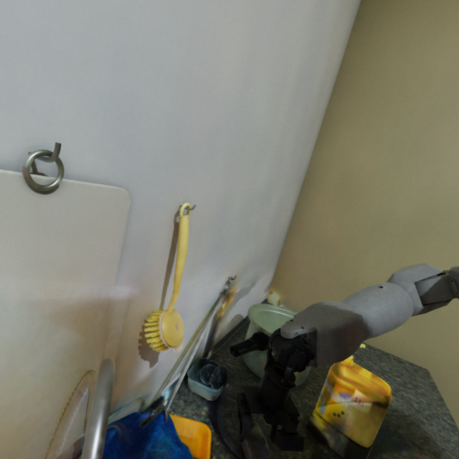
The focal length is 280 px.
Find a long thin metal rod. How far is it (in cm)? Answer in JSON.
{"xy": [166, 414], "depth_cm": 54.7}
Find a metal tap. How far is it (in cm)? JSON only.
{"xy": [99, 428], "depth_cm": 24.2}
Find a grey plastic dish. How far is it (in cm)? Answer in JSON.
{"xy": [201, 387], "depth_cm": 70.3}
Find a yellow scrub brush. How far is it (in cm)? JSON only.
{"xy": [172, 322], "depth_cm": 48.8}
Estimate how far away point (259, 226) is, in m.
0.964
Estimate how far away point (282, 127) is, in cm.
84.5
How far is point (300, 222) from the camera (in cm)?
141.8
